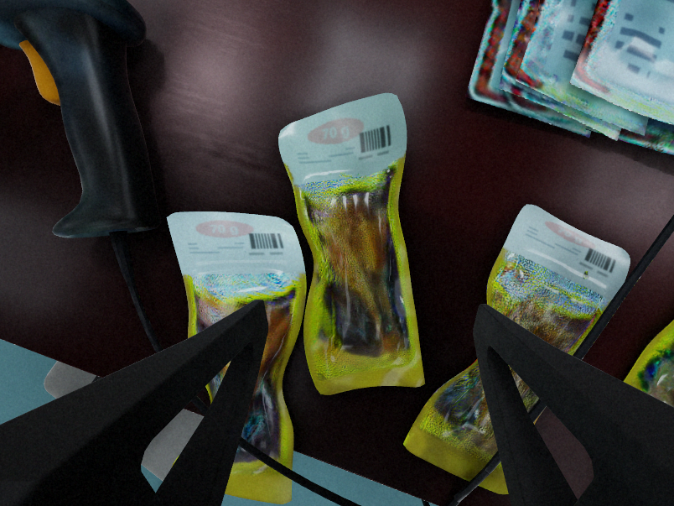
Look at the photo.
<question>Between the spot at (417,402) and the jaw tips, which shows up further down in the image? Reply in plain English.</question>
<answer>In the image, the spot at (417,402) appears further down.</answer>
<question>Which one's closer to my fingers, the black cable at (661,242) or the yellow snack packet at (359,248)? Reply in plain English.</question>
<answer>My pick is the yellow snack packet.</answer>
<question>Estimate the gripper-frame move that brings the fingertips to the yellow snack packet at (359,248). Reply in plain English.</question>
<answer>Shift 8 millimeters left, 16 millimeters down and 75 millimeters forward.</answer>
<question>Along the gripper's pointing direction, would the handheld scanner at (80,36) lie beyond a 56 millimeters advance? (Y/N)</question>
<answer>Y</answer>
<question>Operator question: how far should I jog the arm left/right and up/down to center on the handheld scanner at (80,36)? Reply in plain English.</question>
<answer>Approximately 161 millimeters left and 91 millimeters up.</answer>
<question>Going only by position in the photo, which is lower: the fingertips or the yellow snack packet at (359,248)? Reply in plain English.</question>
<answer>The fingertips are lower in the photo.</answer>
